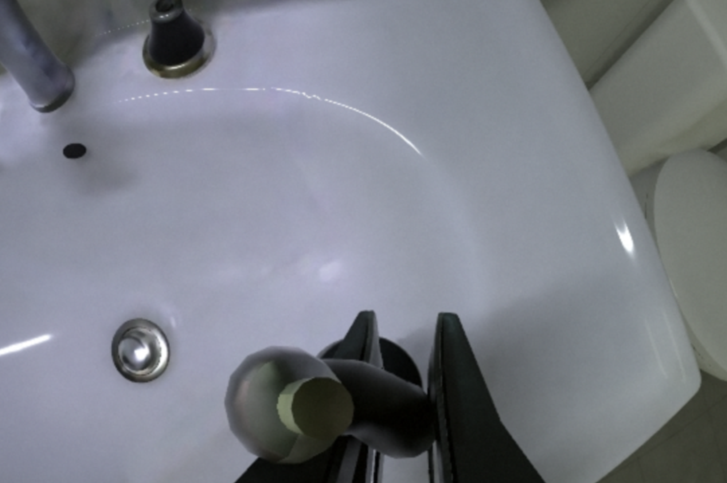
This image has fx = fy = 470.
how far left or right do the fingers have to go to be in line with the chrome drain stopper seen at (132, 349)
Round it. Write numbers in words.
Left twenty-seven centimetres

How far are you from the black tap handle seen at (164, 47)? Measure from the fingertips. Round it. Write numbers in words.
Thirty-one centimetres

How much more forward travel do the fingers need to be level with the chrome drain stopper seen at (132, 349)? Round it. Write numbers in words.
Fourteen centimetres

